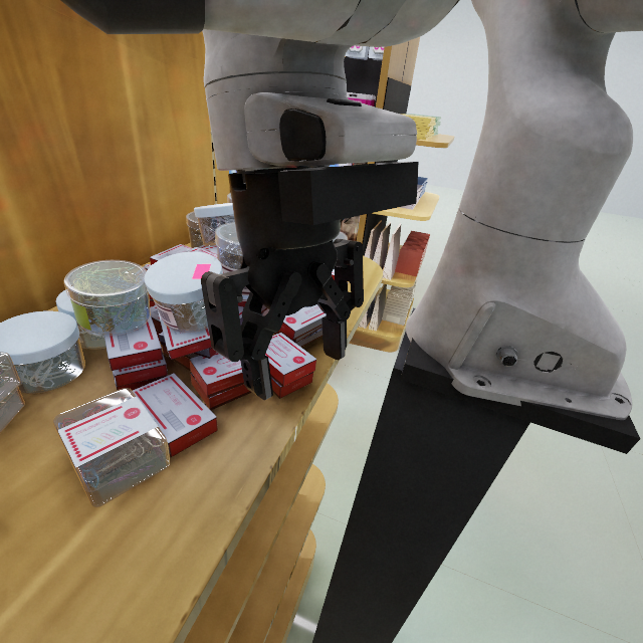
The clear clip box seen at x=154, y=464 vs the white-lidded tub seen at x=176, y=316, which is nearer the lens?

the clear clip box

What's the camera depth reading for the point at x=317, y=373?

35.8 cm

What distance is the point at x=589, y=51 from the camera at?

28.1 cm

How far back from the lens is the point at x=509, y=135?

27.7 cm

